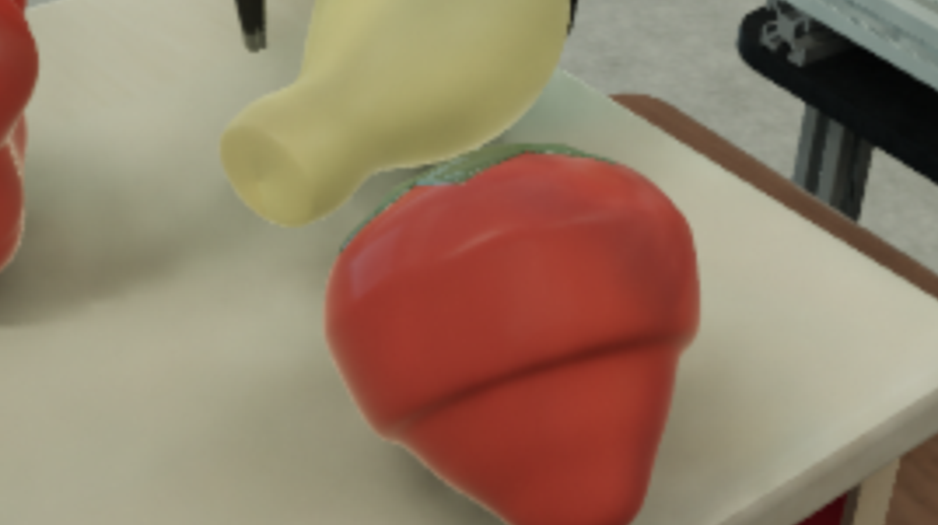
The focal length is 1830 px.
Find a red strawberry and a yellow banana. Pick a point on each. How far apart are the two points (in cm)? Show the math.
Red strawberry: at (505, 320), depth ≈ 18.2 cm
Yellow banana: at (414, 75), depth ≈ 22.4 cm
Difference in the image plane ≈ 3.3 cm
Depth difference = 22.4 - 18.2 = 4.2 cm
Distance = sqrt(difference in the image plane^2 + depth difference^2) = sqrt(3.3^2 + 4.2^2) = 5.3 cm
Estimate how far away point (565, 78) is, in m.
0.285
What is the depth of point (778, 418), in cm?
22.4
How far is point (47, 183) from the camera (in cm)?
24.5
